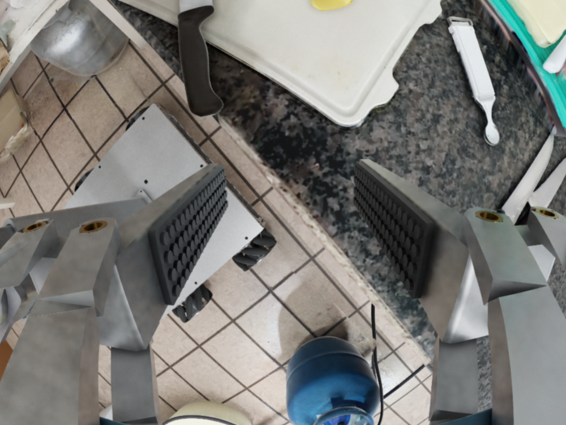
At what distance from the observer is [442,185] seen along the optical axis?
0.304 metres

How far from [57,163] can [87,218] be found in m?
0.996

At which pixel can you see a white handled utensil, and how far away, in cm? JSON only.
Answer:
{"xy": [562, 50], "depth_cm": 21.8}

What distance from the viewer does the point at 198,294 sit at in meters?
1.096

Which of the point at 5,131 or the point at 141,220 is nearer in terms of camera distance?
the point at 141,220

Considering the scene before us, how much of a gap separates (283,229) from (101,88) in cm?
110.6

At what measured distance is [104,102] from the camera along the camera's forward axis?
1153mm

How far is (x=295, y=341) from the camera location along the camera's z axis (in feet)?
4.251

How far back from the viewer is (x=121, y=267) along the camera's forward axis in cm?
4.8

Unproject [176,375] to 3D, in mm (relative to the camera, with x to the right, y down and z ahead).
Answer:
(-553, 848, 1307)

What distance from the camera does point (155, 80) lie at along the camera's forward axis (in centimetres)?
115.1

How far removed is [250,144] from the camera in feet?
0.968

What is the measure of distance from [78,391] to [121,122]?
142.3cm

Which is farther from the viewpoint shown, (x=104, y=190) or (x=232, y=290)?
(x=232, y=290)

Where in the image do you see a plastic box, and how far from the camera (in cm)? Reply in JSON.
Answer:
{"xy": [523, 72], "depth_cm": 27.7}

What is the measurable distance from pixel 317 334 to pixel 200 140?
1018mm

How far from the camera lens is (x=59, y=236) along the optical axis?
0.424 metres

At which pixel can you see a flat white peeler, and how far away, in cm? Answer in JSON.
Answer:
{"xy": [463, 46], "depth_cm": 27.2}

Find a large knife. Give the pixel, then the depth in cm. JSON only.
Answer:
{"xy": [197, 105], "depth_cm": 26.3}

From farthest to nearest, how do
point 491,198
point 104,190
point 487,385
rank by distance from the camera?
point 104,190 > point 487,385 > point 491,198

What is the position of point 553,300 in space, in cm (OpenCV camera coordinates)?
(3.0, 1.0, 2.2)
